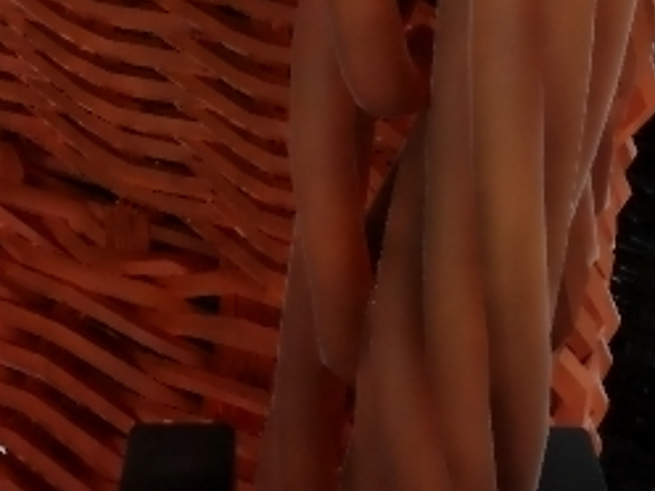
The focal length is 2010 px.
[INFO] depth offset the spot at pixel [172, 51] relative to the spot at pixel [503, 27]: 13.7cm
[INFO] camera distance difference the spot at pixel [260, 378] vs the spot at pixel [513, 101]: 15.4cm
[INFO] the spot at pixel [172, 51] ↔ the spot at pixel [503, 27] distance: 13.9cm
